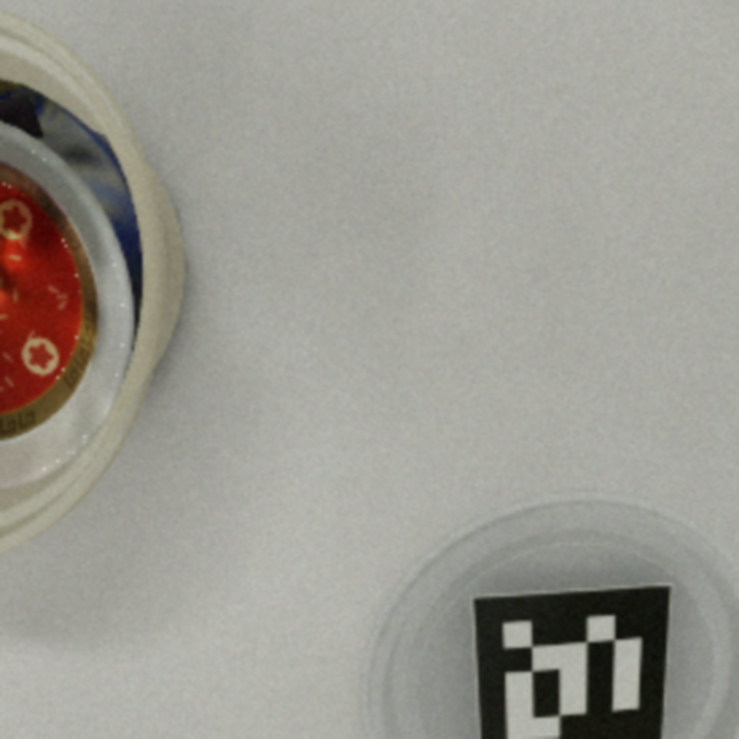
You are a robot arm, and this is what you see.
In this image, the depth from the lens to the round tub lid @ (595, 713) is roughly 227mm.
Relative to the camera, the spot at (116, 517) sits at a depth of 230mm.
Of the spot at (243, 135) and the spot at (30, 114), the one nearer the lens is the spot at (30, 114).
